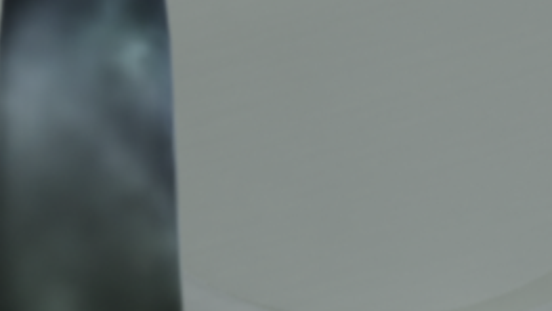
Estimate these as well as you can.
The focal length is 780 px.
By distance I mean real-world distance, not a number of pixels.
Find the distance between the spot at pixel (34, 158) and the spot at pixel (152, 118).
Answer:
12 mm.
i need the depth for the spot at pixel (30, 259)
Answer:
69 mm.
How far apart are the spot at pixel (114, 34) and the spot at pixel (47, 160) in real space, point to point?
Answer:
14 mm.
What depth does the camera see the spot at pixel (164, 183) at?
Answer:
73 mm.
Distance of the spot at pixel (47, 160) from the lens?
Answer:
71 mm.
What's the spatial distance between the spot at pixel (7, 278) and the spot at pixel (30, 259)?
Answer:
3 mm.
